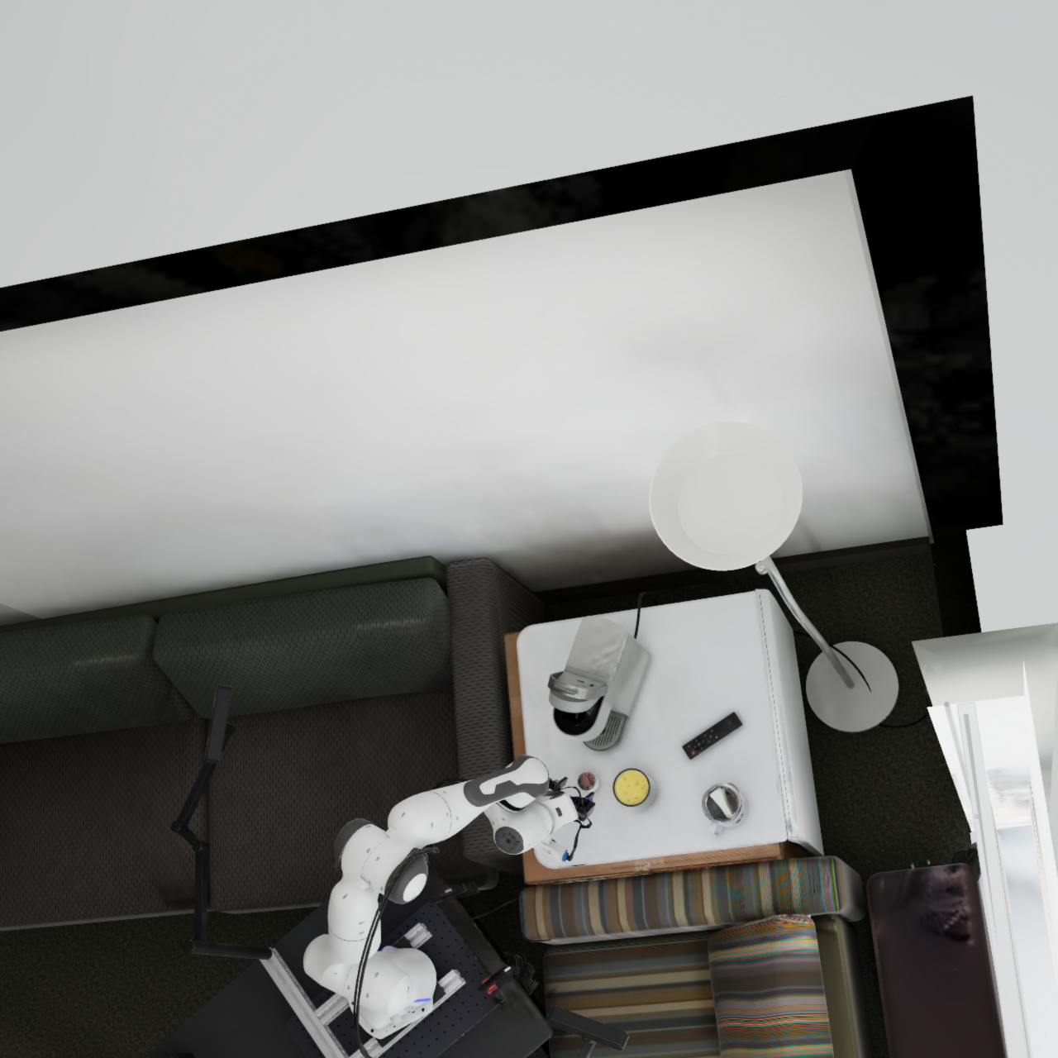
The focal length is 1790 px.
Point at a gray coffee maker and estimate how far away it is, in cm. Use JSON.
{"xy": [598, 720], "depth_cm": 410.0}
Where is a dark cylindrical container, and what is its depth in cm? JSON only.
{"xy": [633, 796], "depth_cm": 420.7}
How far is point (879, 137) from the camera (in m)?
2.751
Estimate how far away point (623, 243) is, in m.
2.860
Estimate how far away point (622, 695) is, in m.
4.232
